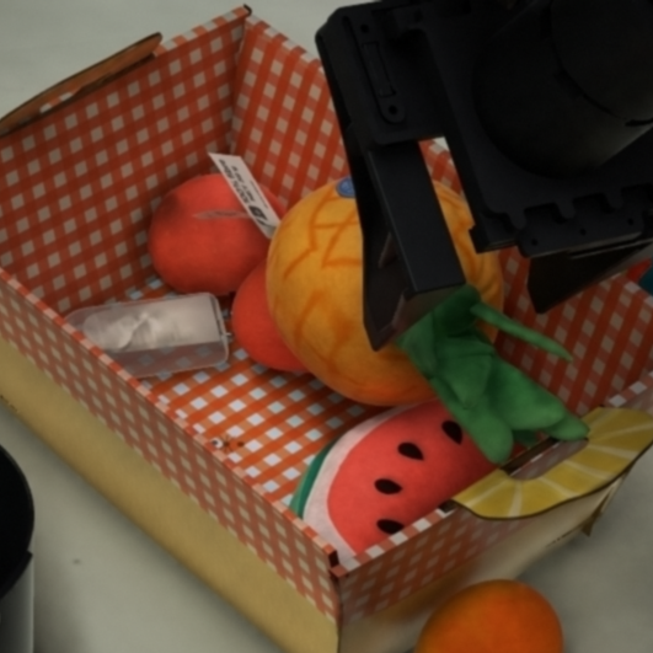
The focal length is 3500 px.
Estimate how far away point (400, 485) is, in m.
1.282
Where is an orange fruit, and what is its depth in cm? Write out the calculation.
Location: (486, 648)
Edge pixels: (416, 643), (562, 643)
Size in the image = 562 - 416 = 146 px
Actual size ≈ 5.3 cm
Distance = focal length × actual size / size in the image = 3500 × 5.3 / 146 = 127.1 cm
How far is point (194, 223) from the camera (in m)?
1.391
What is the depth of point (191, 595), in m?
1.317
